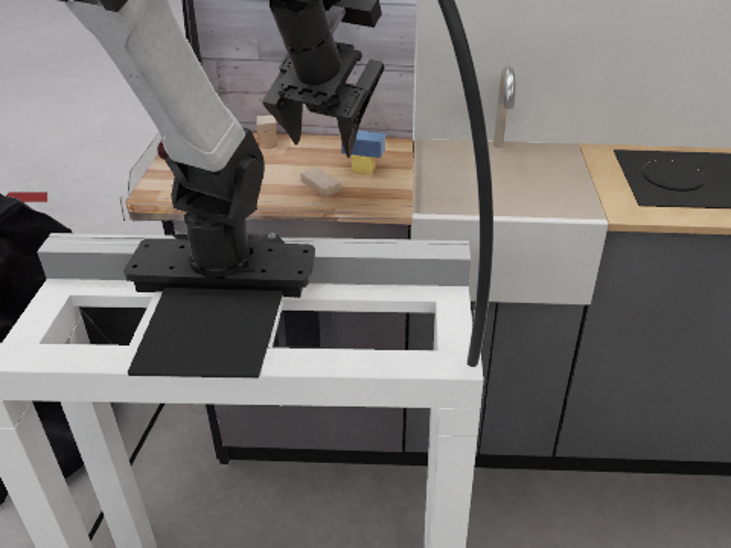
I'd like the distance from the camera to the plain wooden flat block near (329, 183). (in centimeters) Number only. 99.7
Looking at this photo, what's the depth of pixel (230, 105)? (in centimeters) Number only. 113.7
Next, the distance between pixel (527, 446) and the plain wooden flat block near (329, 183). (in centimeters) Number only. 59.3
